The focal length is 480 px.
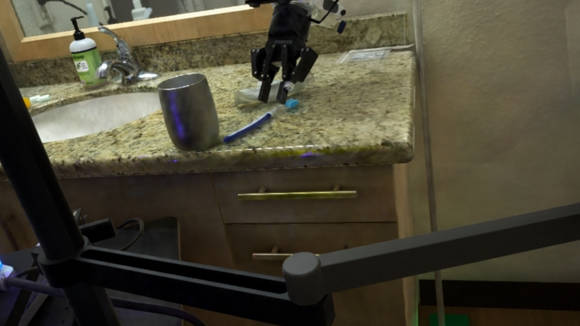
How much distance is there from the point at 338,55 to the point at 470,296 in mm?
848

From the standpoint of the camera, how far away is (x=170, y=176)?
84.7 centimetres

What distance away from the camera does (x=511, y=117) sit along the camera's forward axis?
120.6cm

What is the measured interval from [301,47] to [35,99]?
0.825 m

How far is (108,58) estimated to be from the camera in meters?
1.360

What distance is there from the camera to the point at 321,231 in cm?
82.8

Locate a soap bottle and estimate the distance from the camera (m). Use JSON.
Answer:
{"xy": [89, 56], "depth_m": 1.270}

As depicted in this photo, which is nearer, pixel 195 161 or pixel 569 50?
pixel 195 161

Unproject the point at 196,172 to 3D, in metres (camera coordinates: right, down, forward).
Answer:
(-0.155, 0.016, 0.797)

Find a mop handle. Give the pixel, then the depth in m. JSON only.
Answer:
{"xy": [433, 216], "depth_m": 1.222}

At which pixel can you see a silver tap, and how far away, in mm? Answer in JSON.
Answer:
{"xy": [125, 53], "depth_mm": 1266}

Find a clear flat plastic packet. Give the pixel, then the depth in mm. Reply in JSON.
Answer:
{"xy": [365, 57], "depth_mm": 1118}

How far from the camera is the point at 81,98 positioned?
4.204 feet

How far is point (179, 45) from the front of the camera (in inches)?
50.92

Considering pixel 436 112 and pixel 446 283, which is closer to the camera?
pixel 436 112

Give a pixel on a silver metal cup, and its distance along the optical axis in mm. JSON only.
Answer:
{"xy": [186, 124], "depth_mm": 757}

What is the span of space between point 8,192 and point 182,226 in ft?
1.213

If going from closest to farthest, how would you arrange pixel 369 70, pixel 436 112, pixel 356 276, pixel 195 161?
pixel 356 276 → pixel 195 161 → pixel 369 70 → pixel 436 112

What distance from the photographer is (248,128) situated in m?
0.818

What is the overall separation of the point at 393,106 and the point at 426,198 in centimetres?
61.6

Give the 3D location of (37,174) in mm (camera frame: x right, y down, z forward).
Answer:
(-190, 9, 362)

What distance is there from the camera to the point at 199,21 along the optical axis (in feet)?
4.101

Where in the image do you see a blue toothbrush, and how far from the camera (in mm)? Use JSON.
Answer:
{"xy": [291, 102], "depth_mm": 892}
